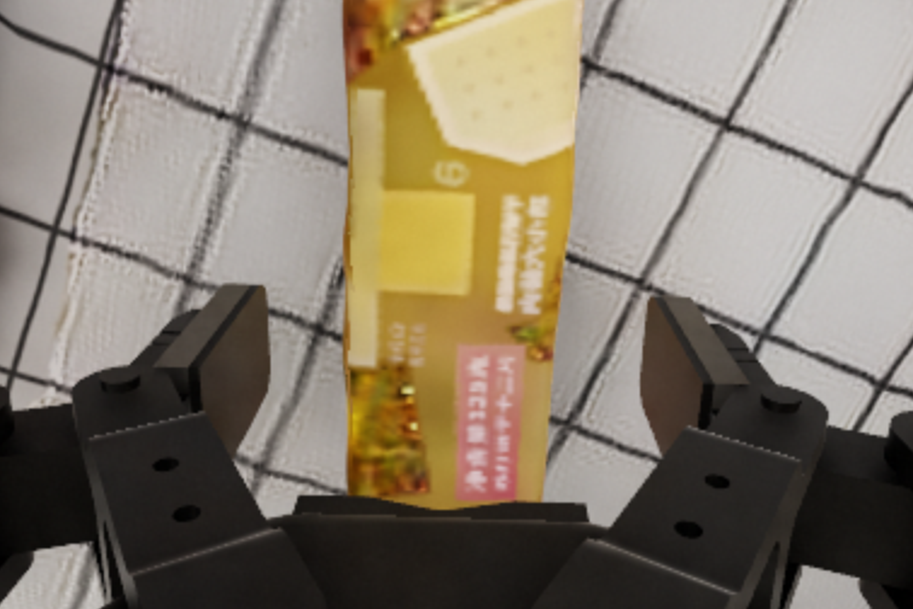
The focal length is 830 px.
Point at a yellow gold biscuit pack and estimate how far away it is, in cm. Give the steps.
Pixel: (477, 22)
Edges: (348, 141), (574, 141)
Apparent span = 574 - 348 = 226 px
Physical span ≈ 4.4 cm
Depth = focal length × physical span / apparent span = 830 × 4.4 / 226 = 16.2 cm
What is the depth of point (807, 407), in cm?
10.7
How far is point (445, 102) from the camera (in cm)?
15.8
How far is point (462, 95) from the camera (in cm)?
15.8
